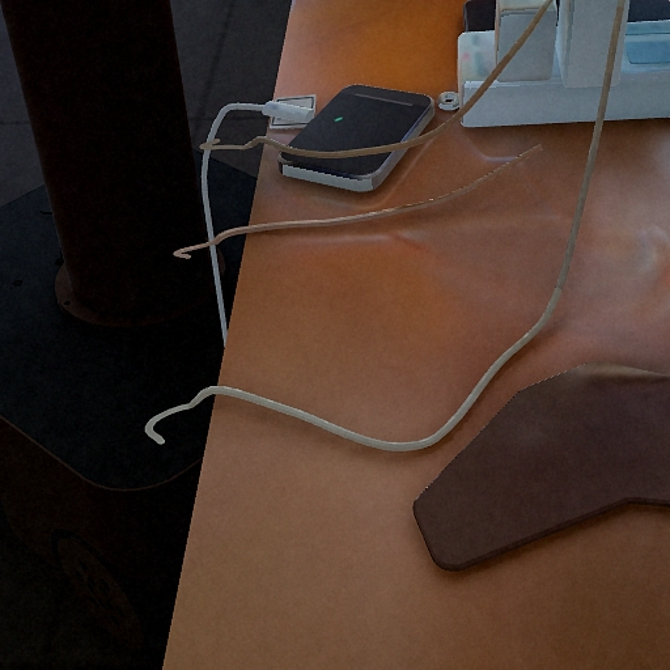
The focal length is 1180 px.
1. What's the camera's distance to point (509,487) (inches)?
The depth is 17in.
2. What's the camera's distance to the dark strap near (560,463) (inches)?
Looks like 18in.
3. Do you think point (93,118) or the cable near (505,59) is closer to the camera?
That's the cable near (505,59).
